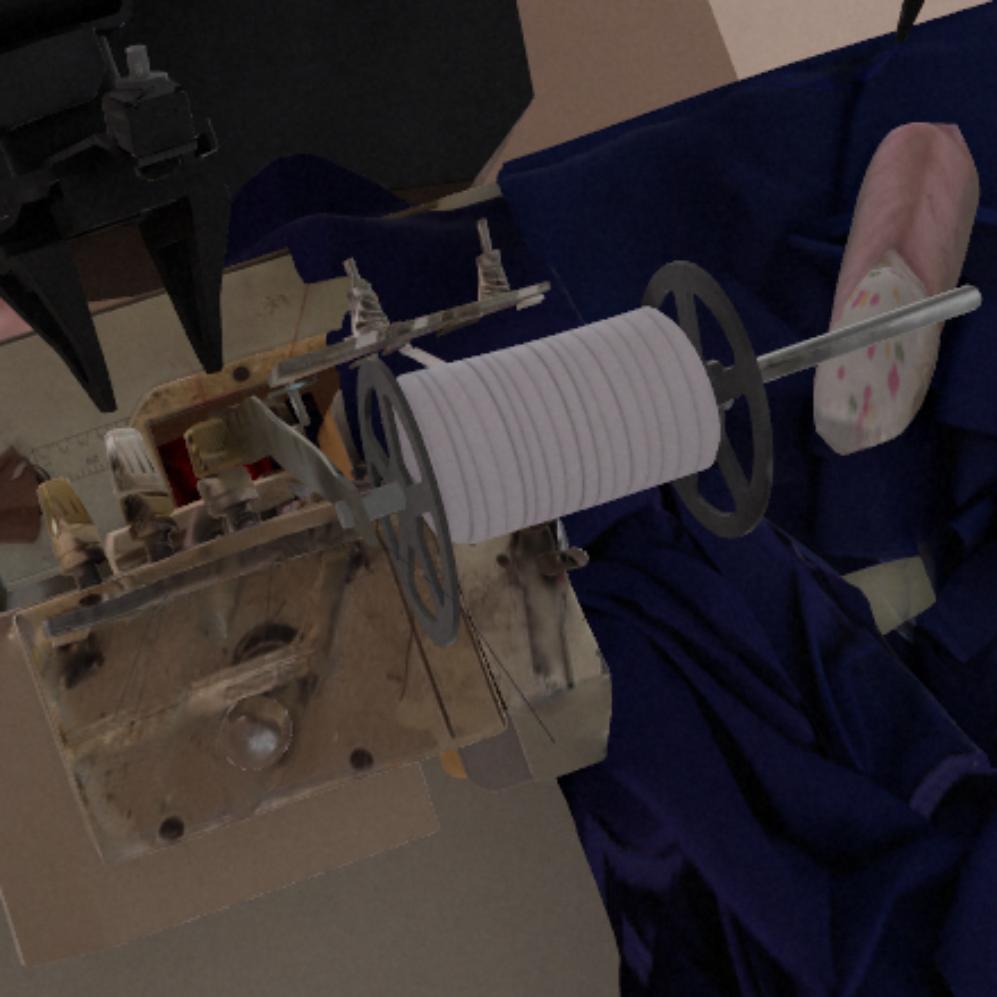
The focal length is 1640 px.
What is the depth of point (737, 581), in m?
0.727
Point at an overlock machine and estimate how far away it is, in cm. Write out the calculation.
Position in the image: (155, 717)
Edge pixels: (272, 369), (606, 747)
Size in pixels = sqrt((606 - 272)**2 + (747 - 369)**2) = 504 px
Physical size ~ 19.5 cm
Depth = focal length * physical size / size in pixels = 1640 * 19.5 / 504 = 63.5 cm
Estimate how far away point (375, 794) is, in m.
0.628
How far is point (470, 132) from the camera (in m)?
1.323
